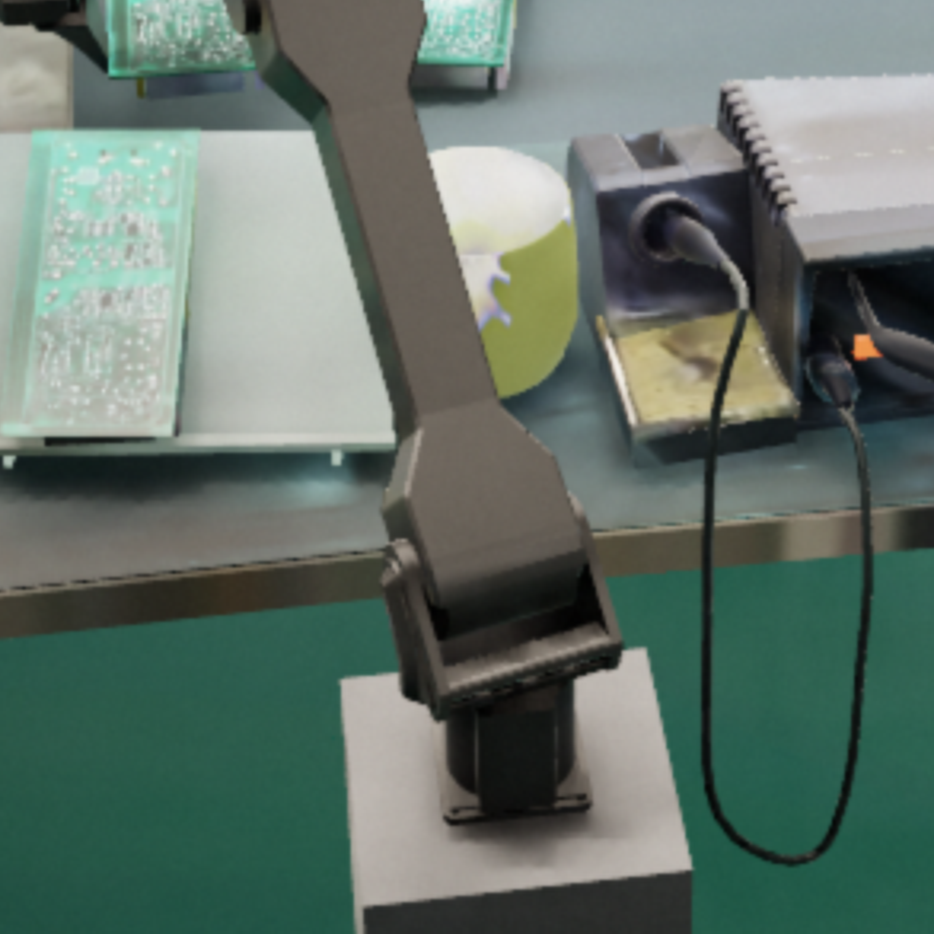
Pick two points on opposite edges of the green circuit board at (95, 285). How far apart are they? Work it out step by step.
Real span ≈ 8.5 cm
Edge pixels: (16, 279), (187, 293)
Span in pixels = √((187 - 16)² + (293 - 279)²) = 172 px
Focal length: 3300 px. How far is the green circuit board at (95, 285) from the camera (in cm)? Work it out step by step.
Distance from the camera = focal length × real span / span in pixels = 3300 × 8.5 / 172 = 163.1 cm
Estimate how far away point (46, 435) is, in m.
1.58
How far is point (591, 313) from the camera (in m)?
1.71
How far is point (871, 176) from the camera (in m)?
1.65
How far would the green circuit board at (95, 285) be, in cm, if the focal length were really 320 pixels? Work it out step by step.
Distance from the camera = focal length × real span / span in pixels = 320 × 8.5 / 172 = 15.8 cm
